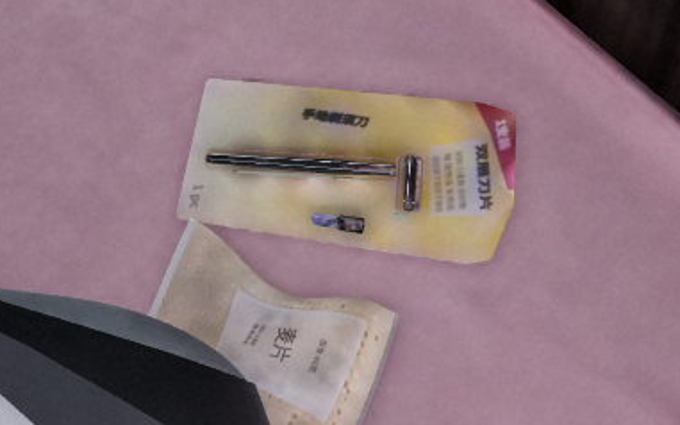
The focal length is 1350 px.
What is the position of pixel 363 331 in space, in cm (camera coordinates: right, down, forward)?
(1.2, 6.4, 73.6)

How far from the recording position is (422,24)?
32.69 inches

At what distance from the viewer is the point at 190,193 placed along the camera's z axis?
78.5 centimetres

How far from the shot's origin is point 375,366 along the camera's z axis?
2.404 feet

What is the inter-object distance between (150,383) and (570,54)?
0.55m

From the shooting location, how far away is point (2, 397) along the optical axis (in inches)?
12.12

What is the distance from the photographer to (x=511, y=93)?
808mm

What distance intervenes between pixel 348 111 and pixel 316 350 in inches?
6.19

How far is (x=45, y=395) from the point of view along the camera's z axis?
12.11 inches

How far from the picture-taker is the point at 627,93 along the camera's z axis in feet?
2.64

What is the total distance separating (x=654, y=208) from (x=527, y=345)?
112 millimetres

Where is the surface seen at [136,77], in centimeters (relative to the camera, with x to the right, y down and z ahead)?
(-12.4, -8.2, 82.1)

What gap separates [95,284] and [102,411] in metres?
0.47

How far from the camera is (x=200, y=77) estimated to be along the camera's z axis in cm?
82.0

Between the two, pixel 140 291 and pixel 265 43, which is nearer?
pixel 140 291

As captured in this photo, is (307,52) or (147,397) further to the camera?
(307,52)
